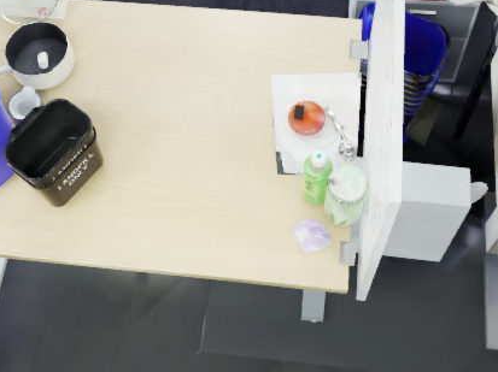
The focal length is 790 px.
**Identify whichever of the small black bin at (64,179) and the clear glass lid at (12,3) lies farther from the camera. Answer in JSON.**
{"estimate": "clear glass lid"}

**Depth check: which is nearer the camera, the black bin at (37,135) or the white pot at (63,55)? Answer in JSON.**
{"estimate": "black bin"}

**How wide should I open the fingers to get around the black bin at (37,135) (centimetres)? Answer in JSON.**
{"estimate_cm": 15}

